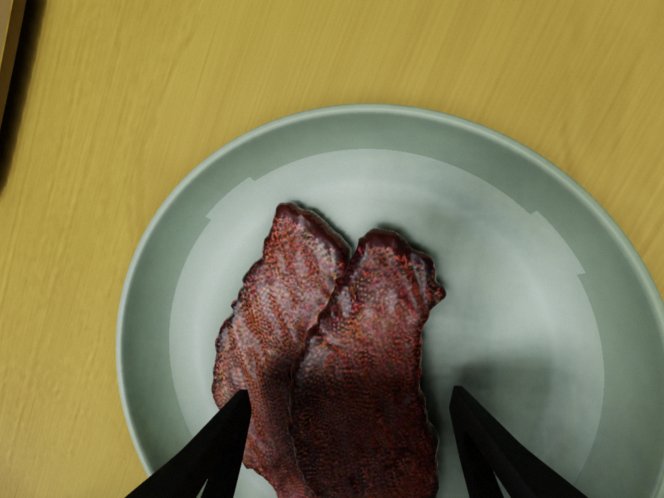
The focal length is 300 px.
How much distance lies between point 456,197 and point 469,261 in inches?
1.06

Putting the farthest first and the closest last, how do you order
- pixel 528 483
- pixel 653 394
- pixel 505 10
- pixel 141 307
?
pixel 141 307, pixel 505 10, pixel 653 394, pixel 528 483

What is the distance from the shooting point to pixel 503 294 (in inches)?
4.65

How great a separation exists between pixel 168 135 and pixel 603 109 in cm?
19.5

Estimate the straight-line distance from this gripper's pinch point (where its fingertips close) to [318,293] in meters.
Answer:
0.044

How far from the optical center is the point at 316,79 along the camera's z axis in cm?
13.6

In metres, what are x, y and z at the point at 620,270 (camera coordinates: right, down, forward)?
(0.092, 0.007, 0.089)

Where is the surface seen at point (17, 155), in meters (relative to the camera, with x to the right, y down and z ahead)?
(-0.182, -0.054, 0.185)

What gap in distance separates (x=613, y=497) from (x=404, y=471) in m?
0.073

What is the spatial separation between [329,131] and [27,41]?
19.2 cm

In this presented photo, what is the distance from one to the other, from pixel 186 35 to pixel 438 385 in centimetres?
20.4

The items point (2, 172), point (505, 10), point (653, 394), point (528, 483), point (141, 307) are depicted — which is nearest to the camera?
point (528, 483)

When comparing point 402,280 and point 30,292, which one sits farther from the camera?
point 30,292

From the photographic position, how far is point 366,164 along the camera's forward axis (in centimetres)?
12.4

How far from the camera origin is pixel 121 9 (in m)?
0.158

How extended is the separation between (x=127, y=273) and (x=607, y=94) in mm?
205

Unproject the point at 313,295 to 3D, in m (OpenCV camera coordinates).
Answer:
(-0.007, 0.020, 0.126)

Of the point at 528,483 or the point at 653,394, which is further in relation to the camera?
the point at 653,394

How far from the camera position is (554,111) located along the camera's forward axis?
11.3 centimetres

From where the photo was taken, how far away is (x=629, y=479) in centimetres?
9.6

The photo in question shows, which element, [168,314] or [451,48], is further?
[168,314]

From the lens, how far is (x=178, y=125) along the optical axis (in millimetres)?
156

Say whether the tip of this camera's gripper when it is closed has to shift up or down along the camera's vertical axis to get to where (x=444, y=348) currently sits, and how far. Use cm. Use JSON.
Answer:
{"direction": "up", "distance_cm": 1.8}

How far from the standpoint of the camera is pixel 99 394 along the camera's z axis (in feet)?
0.612

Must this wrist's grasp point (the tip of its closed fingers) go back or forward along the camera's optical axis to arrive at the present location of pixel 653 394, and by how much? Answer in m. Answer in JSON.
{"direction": "back", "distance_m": 0.030}

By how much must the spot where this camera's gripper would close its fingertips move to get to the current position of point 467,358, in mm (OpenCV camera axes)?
(51, -14, 3)

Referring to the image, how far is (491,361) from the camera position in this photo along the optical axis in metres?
0.122
